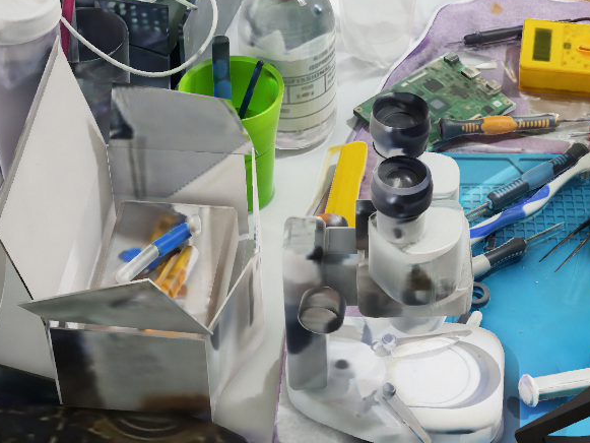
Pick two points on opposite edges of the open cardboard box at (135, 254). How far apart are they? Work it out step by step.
True size ≈ 22.9 cm
Edge pixels: (80, 407), (195, 93)
Size in pixels = √((195 − 80)² + (407 − 93)²) = 334 px
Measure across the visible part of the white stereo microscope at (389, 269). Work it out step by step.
True size ≈ 11.7 cm
Edge pixels: (282, 273), (471, 266)
Size in pixels = √((471 − 282)² + (273 − 266)²) = 189 px
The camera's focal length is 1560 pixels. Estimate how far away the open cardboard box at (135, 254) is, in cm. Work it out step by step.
Depth = focal length × true size / size in pixels = 1560 × 22.9 / 334 = 107.0 cm
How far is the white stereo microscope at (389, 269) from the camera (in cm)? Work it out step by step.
Depth = focal length × true size / size in pixels = 1560 × 11.7 / 189 = 96.6 cm
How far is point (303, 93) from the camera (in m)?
1.22
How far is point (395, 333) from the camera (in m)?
1.07
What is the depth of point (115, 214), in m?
1.18
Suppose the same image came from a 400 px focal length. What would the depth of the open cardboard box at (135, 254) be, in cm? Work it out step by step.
Depth = focal length × true size / size in pixels = 400 × 22.9 / 334 = 27.4 cm
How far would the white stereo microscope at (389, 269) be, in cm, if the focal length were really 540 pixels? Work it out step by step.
Depth = focal length × true size / size in pixels = 540 × 11.7 / 189 = 33.4 cm
